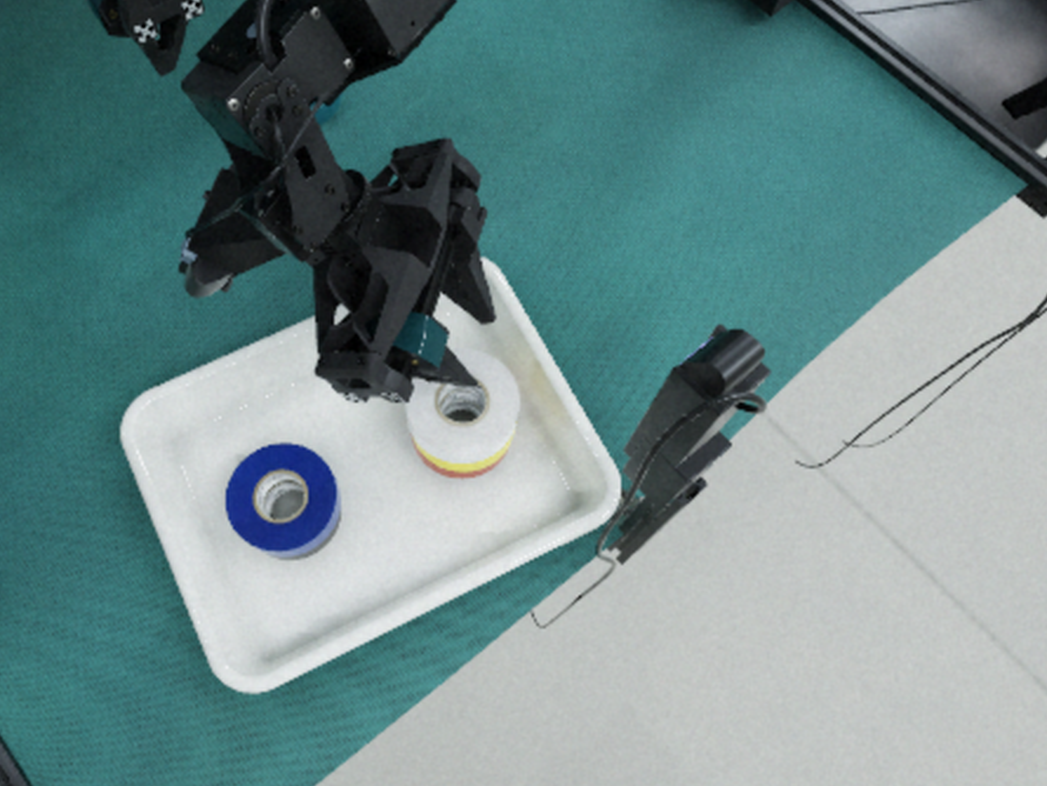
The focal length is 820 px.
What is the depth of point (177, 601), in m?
0.57
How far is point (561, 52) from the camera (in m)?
0.70
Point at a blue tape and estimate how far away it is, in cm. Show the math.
Pixel: (281, 457)
Edge pixels: (230, 526), (333, 474)
Span in pixels = √((333 - 230)² + (526 - 474)²) = 115 px
True span ≈ 7.6 cm
Depth = focal length · true span / span in pixels = 820 · 7.6 / 115 = 54.2 cm
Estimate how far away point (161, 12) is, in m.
0.45
